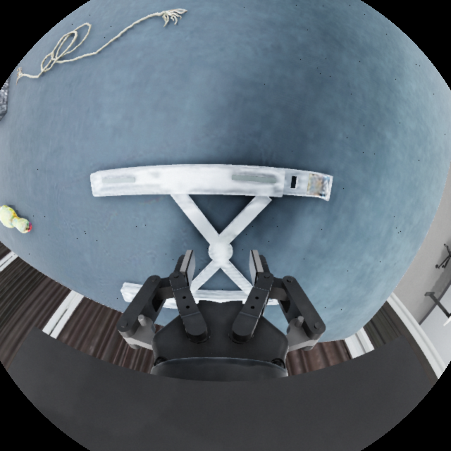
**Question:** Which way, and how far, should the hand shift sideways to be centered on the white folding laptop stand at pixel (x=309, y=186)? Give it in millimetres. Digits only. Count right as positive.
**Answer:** 96

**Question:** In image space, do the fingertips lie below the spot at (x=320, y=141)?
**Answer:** yes

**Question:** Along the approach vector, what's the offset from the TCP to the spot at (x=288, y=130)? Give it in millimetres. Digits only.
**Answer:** 40

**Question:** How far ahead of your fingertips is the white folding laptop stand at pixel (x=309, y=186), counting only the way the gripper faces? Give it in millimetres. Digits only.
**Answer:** 32

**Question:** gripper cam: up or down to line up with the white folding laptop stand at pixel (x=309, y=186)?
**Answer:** up

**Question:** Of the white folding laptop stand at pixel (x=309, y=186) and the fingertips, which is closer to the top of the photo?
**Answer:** the white folding laptop stand at pixel (x=309, y=186)

